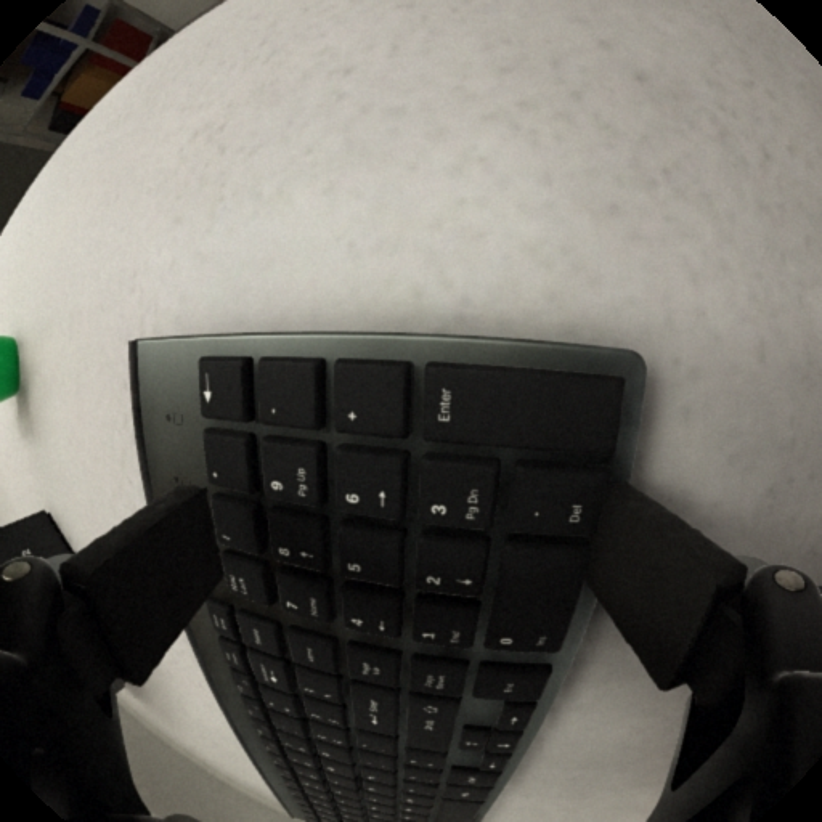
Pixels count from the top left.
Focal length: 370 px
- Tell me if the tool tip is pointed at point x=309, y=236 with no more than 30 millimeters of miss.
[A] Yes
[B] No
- [B] No
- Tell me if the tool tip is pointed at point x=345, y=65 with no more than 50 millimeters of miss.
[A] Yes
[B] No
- [B] No
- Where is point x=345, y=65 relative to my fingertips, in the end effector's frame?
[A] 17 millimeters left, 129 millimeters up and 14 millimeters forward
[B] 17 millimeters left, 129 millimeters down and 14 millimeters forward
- [A] 17 millimeters left, 129 millimeters up and 14 millimeters forward
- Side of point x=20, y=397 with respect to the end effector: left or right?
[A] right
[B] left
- [B] left
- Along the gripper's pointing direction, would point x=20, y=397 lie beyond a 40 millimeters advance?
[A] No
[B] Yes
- [B] Yes
